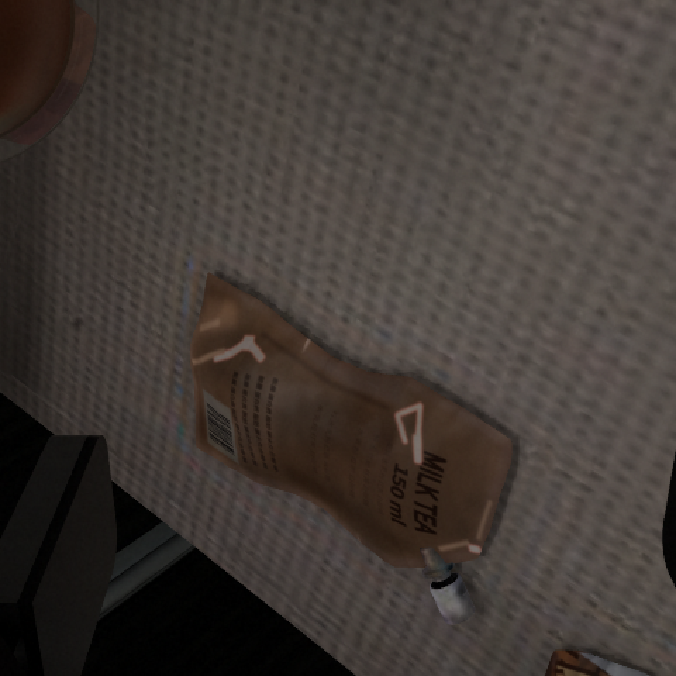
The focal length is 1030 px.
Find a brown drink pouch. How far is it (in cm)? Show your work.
Pixel: (352, 462)
Endpoints: (190, 348), (491, 523)
Span in pixels = √((491 - 190)² + (523 - 348)²) = 348 px
Physical span ≈ 17.9 cm
Distance = focal length × physical span / span in pixels = 1030 × 17.9 / 348 = 53.0 cm
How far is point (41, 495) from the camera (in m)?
0.127
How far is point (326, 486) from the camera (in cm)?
52.7
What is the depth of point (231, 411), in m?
0.534
